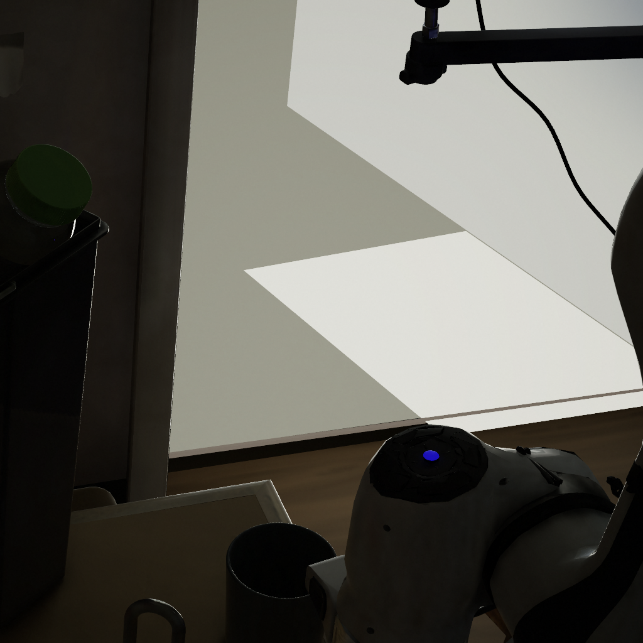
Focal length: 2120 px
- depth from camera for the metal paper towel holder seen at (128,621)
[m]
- 1.31 meters
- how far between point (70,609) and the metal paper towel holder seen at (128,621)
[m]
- 0.43 meters
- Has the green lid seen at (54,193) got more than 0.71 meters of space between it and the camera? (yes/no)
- yes
